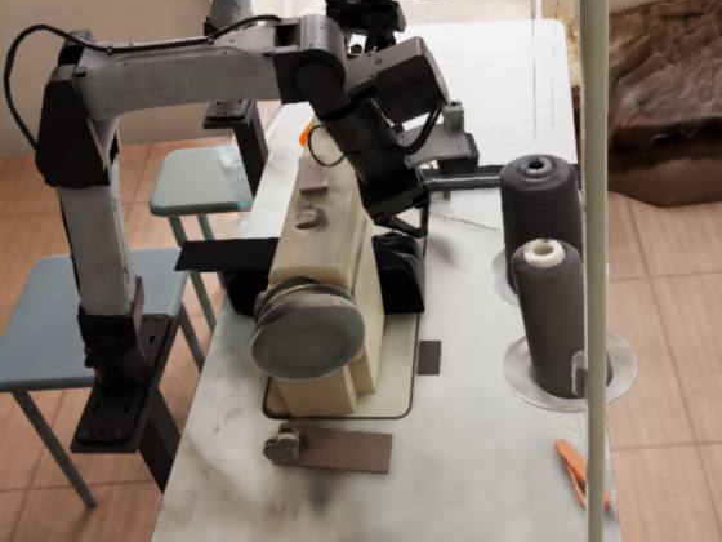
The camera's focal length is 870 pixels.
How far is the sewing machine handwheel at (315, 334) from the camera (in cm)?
92.7
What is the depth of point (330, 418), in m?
1.061
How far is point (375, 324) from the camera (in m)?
1.104
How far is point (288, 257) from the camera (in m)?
0.945
